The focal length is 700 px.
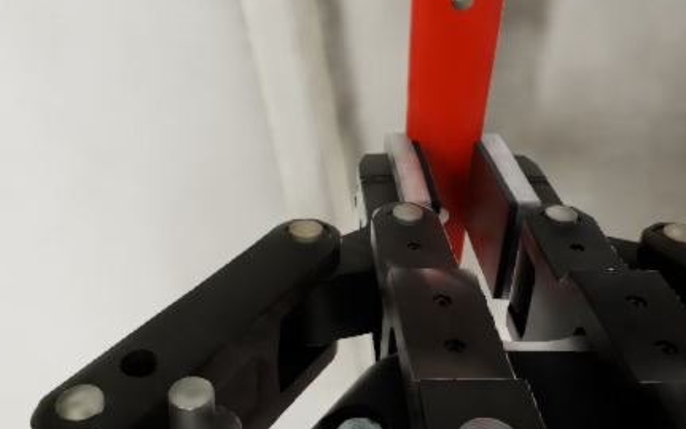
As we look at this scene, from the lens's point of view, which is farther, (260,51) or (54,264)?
(54,264)

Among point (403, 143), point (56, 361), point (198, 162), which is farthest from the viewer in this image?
point (56, 361)

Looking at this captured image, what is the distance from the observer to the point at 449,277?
0.10 m

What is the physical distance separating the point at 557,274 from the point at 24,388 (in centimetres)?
22.5

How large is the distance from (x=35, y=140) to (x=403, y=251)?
0.14m

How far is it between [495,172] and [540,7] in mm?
67

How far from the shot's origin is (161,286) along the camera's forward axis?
0.24m

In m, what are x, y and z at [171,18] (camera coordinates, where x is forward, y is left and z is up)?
(0.191, 0.049, 0.056)

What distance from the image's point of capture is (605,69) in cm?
19.8

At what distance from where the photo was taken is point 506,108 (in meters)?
0.20

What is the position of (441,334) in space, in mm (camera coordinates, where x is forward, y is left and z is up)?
(90, -12, -15)

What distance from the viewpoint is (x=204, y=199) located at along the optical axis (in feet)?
0.73

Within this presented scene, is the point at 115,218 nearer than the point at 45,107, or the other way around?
the point at 45,107

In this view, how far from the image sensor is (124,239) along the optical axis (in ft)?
0.75

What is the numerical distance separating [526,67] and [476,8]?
0.06m

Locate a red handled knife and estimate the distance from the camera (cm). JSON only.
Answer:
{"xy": [443, 26], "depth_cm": 14.3}

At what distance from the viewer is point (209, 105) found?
20.5 centimetres

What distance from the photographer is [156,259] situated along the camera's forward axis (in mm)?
234
